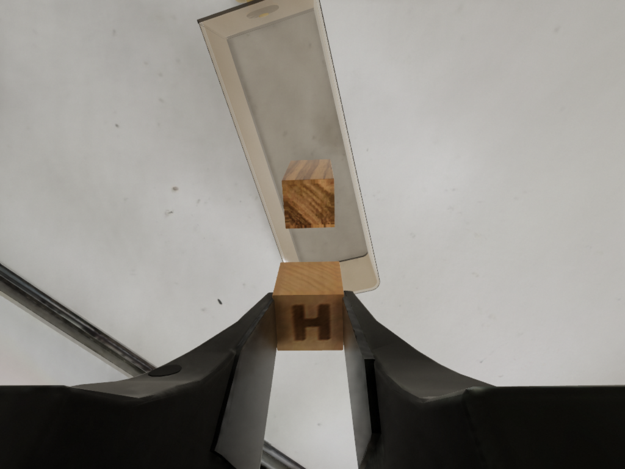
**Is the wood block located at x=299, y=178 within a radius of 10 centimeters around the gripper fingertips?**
yes

